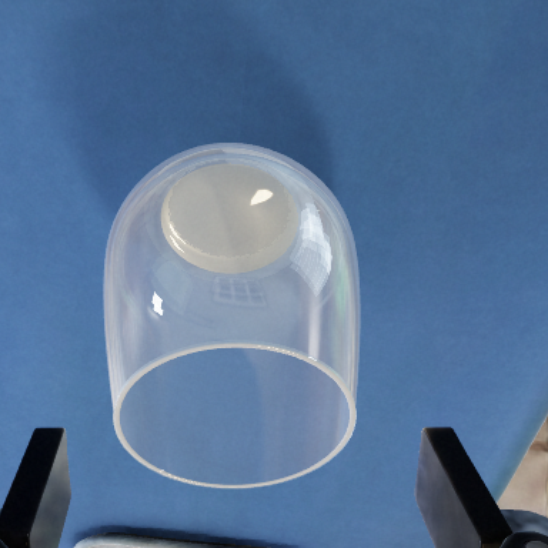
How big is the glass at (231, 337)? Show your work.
Physical span ≈ 11.3 cm
Edges: (231, 142), (231, 489)
Span in the image = 489 − 142 = 347 px
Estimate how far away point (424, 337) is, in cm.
31.6
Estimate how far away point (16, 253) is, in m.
0.30
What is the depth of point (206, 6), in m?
0.22
